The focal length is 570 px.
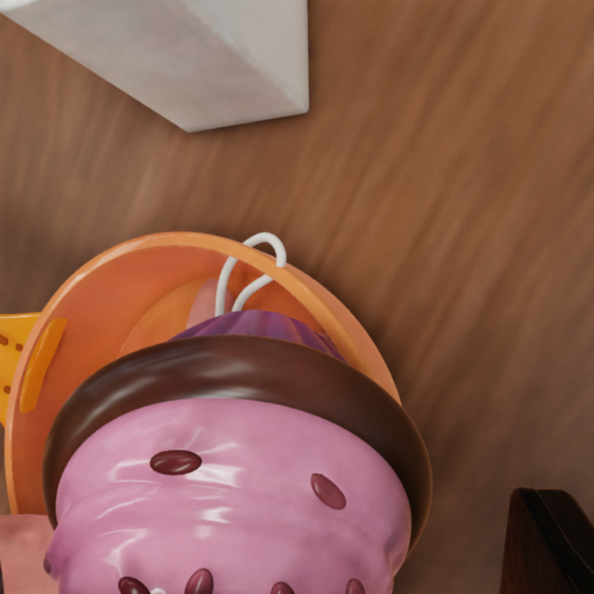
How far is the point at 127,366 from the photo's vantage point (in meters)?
0.065

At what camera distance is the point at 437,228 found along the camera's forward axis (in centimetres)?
11.8

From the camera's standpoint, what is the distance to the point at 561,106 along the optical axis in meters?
0.109

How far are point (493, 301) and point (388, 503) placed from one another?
62mm

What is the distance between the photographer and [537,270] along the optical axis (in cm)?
11.0

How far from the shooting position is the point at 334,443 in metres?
0.061

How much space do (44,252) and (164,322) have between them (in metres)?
0.050

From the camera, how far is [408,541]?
6.9 cm

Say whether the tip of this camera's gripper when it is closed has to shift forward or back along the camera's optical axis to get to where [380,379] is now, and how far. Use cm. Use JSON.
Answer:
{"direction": "forward", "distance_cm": 2.2}

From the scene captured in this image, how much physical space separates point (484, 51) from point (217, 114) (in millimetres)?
59

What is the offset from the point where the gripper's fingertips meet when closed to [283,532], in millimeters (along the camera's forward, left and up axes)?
(-19, -5, 7)

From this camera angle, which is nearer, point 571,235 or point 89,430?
point 89,430

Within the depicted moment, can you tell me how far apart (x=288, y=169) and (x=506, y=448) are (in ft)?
0.250

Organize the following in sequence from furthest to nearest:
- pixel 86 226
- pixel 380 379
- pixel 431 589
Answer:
1. pixel 86 226
2. pixel 431 589
3. pixel 380 379

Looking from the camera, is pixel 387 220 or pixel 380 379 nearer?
pixel 380 379

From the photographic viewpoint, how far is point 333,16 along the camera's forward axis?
0.129 meters

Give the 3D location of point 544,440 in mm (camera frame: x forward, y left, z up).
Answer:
(109, -48, -28)

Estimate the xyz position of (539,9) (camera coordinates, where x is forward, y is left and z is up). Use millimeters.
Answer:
(111, -48, 57)

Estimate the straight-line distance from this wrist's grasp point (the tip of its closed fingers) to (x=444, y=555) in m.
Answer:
0.059

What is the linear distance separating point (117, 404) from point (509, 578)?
0.165 feet

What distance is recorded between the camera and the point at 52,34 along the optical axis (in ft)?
0.317

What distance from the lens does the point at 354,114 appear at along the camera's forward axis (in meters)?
0.126

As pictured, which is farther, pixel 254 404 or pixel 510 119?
pixel 510 119

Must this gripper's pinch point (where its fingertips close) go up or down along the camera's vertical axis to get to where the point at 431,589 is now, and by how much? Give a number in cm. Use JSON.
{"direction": "down", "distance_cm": 3.0}

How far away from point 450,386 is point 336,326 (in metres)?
0.037

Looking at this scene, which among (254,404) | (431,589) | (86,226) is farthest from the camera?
(86,226)

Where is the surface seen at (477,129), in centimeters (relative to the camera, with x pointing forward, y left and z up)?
(11.5, -3.7, 3.4)
